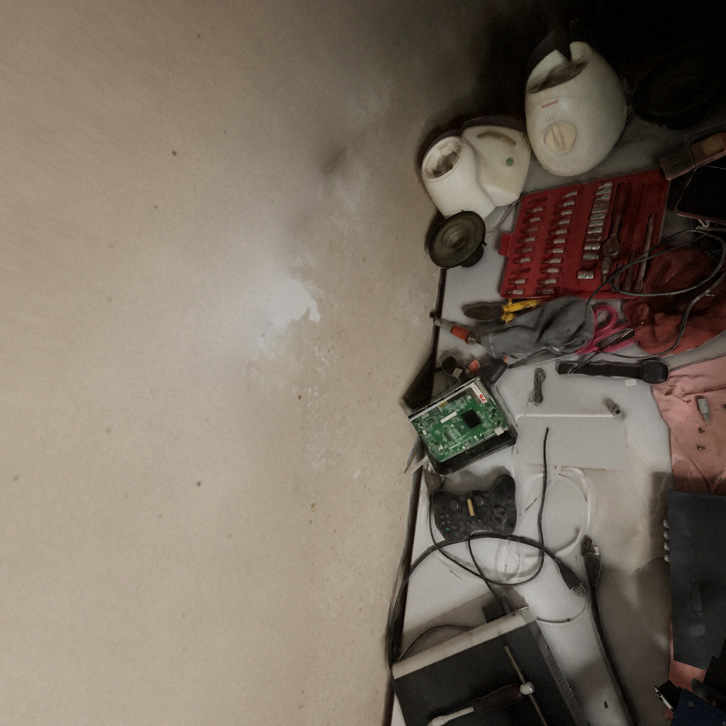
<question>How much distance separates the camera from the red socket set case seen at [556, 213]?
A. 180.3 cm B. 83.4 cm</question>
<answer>B</answer>
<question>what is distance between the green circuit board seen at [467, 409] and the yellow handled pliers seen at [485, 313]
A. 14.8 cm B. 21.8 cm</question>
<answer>B</answer>
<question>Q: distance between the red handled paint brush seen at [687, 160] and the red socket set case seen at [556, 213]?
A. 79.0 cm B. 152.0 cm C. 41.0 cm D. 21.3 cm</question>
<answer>D</answer>
